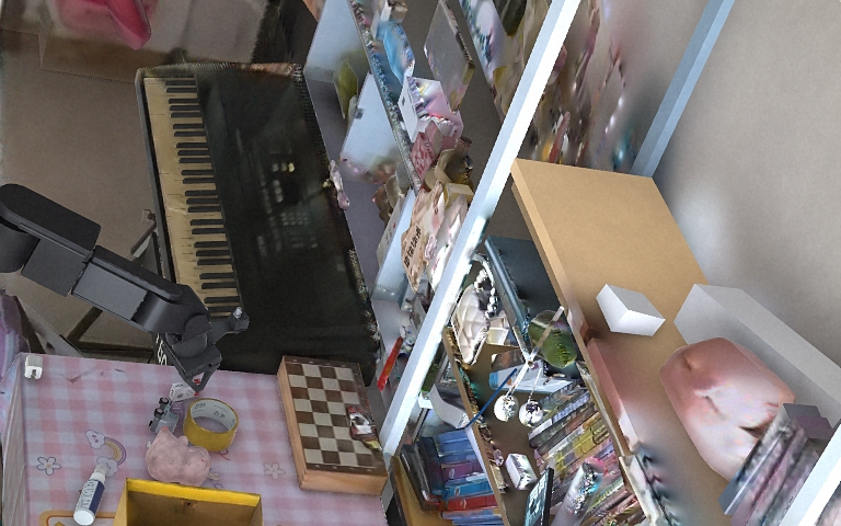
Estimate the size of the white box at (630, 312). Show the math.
Actual size: about 9.0 cm
Edges: (599, 304), (663, 322)
Apparent size = sqrt((663 - 599)^2 + (322 - 304)^2) = 66 px
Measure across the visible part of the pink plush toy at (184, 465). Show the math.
Actual size: about 10.8 cm
Edges: (146, 444), (206, 477)
Apparent size = sqrt((206 - 146)^2 + (477 - 444)^2) = 68 px
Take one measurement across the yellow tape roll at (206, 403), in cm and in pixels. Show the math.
Actual size: about 8.5 cm
Edges: (186, 416), (235, 432)
Apparent size = sqrt((235 - 186)^2 + (432 - 416)^2) = 52 px
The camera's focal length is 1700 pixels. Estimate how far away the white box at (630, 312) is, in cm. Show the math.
Depth = focal length * actual size / apparent size = 1700 * 9.0 / 66 = 231.8 cm
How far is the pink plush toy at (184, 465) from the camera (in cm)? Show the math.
Depth = focal length * actual size / apparent size = 1700 * 10.8 / 68 = 270.0 cm
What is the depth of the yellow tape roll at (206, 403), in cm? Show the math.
Depth = focal length * actual size / apparent size = 1700 * 8.5 / 52 = 277.9 cm
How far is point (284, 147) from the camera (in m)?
3.462
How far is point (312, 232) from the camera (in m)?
3.248
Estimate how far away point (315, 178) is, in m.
3.388
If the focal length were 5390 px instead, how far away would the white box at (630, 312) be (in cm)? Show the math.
Depth = focal length * actual size / apparent size = 5390 * 9.0 / 66 = 735.0 cm
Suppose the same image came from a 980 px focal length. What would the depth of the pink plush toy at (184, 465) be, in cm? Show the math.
Depth = focal length * actual size / apparent size = 980 * 10.8 / 68 = 155.6 cm
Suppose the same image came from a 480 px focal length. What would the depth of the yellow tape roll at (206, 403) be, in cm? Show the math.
Depth = focal length * actual size / apparent size = 480 * 8.5 / 52 = 78.5 cm
